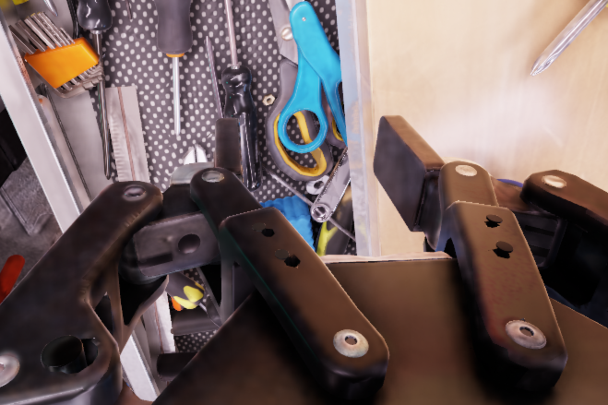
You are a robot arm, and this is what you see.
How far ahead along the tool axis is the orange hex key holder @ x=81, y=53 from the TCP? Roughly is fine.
7 inches
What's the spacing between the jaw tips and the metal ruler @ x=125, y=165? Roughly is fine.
9 inches
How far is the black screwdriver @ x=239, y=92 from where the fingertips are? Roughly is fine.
7 inches
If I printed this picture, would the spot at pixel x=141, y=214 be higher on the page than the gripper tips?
No
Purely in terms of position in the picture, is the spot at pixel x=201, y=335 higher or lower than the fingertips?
Lower
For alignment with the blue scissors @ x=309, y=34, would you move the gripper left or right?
Right
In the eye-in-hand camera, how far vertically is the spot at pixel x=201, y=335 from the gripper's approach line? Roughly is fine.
Down: 11 inches
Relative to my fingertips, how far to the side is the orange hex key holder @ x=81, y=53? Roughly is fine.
Left: 5 inches
